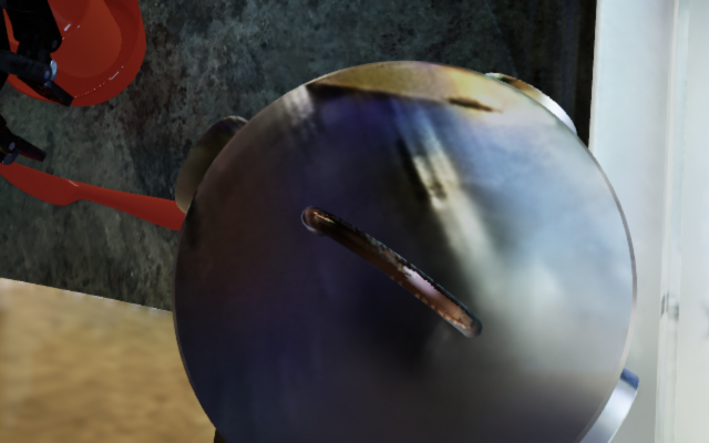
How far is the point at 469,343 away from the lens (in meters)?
0.291

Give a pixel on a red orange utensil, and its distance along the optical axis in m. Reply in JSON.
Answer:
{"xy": [143, 209], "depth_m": 0.666}

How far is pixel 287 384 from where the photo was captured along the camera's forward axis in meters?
0.298

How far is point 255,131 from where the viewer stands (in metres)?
0.322

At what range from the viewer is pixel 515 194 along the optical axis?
0.302 meters

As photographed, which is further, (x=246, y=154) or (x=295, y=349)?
(x=246, y=154)

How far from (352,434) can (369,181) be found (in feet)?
0.287

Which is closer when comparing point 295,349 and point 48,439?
point 295,349

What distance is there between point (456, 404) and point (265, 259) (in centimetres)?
8.3

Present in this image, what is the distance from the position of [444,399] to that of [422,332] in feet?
0.076

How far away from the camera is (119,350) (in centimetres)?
53.6

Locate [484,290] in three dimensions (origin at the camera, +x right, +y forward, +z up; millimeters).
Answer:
(44, 294, -23)

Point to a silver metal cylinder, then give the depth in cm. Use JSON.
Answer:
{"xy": [420, 286], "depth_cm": 26.3}

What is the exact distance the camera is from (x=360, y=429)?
0.292 meters

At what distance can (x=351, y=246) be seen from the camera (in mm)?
267

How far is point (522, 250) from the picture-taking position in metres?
0.296

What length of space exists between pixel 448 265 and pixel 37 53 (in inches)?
13.93

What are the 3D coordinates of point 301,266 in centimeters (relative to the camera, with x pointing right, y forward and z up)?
(-1.8, 30.4, -1.6)
